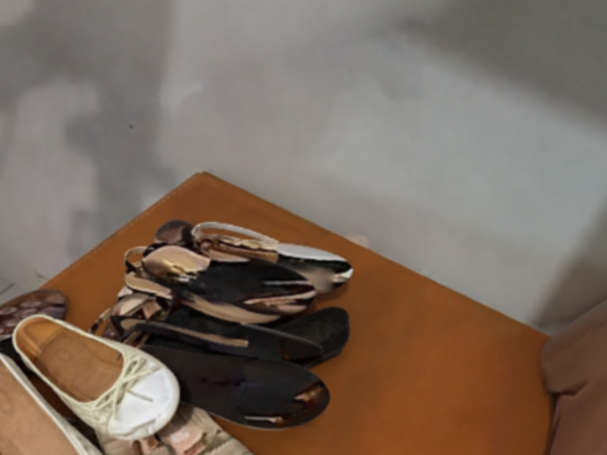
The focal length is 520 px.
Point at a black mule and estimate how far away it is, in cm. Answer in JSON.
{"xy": [281, 393], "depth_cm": 58.6}
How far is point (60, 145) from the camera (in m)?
1.100
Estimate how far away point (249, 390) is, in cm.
58.0
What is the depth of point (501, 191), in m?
0.727
